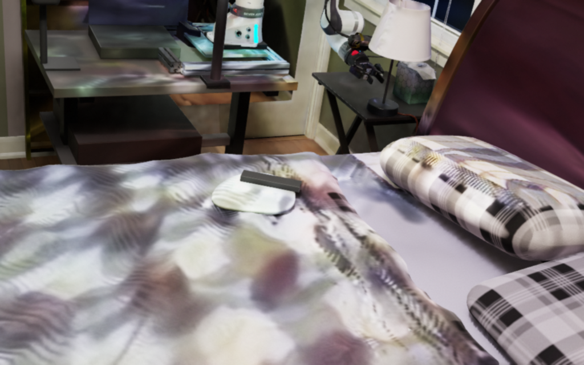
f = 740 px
**Question:** Camera-to-plaid pillow located at (550, 223) range?
**Answer:** Around 1.79 m

**Question:** is the remote control located at (274, 182) behind the table lamp located at (410, 39) depth-wise
**Answer:** No

**Question:** What's the as-the-crow-flies distance from the table lamp located at (410, 39) to the plaid pillow located at (550, 223)?
**Answer:** Around 1.02 m

**Question:** For my depth test, please say which of the spot at (375, 98) and the spot at (416, 170) is the farther object.
**Answer:** The spot at (375, 98)

**Question:** Looking at this photo, what's the depth of the spot at (148, 123)?
**Answer:** Around 2.88 m

